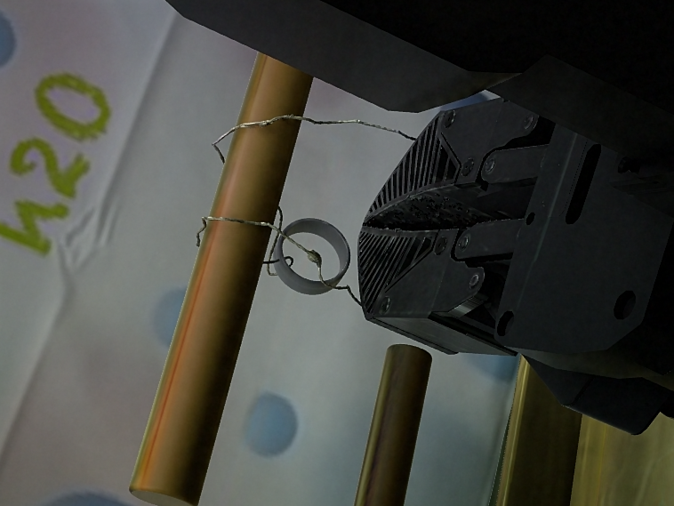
The surface at (362, 70) is how far from the camera?

approx. 0.147 meters

Need depth of the silver ring pendant at (302, 286) from the camera.

approx. 0.345 meters

what's the gap in depth from the wooden jewelry holder tray at (213, 289) to the surface at (537, 406)

approx. 0.222 meters

Need depth of the surface at (287, 123) from the camera.

approx. 0.335 meters

Which of the surface at (597, 483) and the surface at (585, 238) is at the front, depth-wise?

the surface at (585, 238)

whether the surface at (510, 184) is farther from the viewer than the surface at (669, 196)

yes

How distant is the silver ring pendant at (302, 286) from the wooden jewelry holder tray at (213, 289)?

approx. 0.040 meters

Kindly provide the distance between the surface at (597, 483) and the surface at (585, 238).

approx. 0.327 meters

